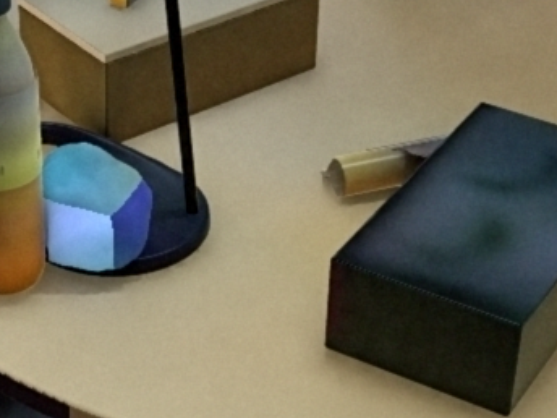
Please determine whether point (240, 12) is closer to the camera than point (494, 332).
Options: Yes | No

No

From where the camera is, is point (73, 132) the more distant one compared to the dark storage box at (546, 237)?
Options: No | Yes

Yes

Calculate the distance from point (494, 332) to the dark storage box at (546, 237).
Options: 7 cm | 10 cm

10 cm

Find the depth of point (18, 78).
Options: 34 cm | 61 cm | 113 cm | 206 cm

113 cm

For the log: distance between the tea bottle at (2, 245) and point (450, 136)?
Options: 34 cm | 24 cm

34 cm

